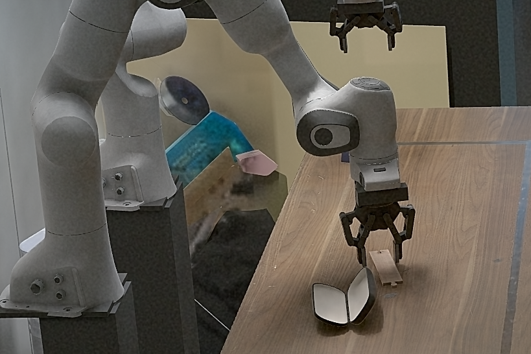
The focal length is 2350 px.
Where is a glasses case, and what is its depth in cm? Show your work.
Location: (327, 305)
Opposite edges: (313, 311), (377, 290)
Span in pixels = sqrt((377 - 313)^2 + (311 - 290)^2) = 67 px
Actual span: about 11.6 cm
Distance from the camera = focal length * actual span / span in pixels = 2350 * 11.6 / 67 = 406.9 cm
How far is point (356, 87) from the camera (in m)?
4.107
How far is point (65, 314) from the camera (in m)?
4.153
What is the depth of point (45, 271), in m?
4.160
